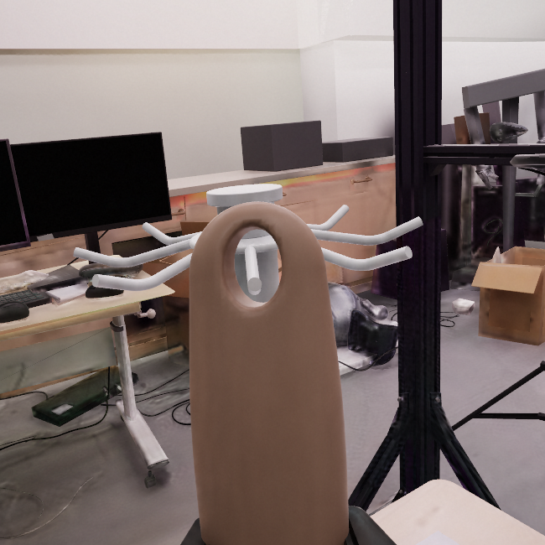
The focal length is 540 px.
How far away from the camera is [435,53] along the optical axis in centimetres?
127.7

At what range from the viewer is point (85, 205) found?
1773mm

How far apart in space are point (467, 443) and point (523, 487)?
0.25 m

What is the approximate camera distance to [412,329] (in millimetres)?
1420

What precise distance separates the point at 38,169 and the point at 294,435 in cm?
180.1

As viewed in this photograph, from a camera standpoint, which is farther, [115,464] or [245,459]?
[115,464]

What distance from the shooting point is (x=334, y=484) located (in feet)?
0.26

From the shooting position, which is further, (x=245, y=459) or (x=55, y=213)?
(x=55, y=213)

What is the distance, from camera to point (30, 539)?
1.54m

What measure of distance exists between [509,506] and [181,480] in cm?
98.1

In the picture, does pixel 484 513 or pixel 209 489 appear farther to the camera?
pixel 484 513

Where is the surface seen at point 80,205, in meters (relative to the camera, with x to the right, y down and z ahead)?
(-0.637, -0.222, 1.766)

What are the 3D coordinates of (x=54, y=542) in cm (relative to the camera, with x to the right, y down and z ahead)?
(-61.9, 76.5, 152.1)

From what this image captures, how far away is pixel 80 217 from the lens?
177.2 cm

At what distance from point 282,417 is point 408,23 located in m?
1.34

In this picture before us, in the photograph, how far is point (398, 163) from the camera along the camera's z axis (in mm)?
1349

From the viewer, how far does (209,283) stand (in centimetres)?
8.1
